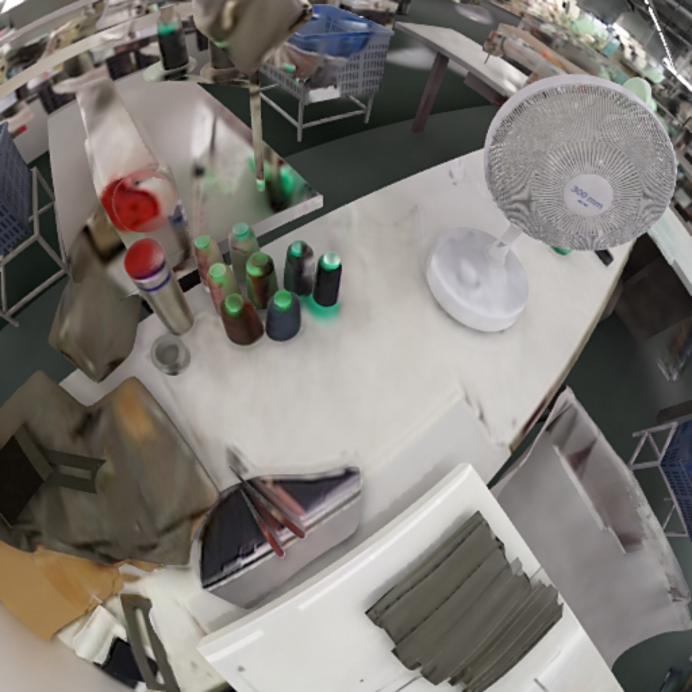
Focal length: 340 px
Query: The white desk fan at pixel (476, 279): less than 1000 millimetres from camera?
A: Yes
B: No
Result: A
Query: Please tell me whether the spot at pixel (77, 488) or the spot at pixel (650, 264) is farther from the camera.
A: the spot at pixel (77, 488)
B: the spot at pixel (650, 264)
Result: B
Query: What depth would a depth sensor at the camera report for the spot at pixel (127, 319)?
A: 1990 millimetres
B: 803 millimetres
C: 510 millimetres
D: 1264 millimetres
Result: C
